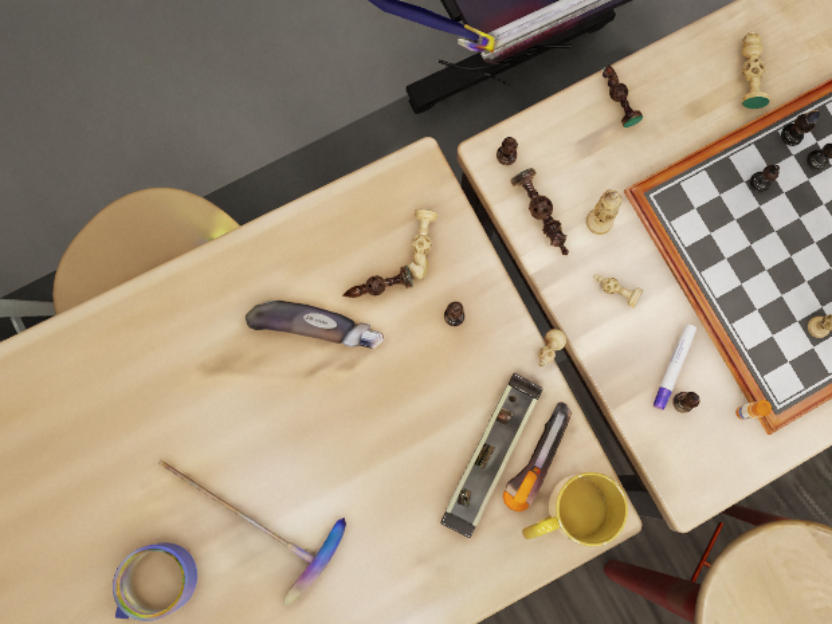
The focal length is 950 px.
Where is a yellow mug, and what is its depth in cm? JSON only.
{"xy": [599, 497], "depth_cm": 122.5}
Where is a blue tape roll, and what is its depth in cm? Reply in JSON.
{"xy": [124, 572], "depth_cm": 113.6}
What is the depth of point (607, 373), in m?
1.255
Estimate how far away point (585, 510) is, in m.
1.221
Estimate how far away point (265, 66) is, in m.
2.309
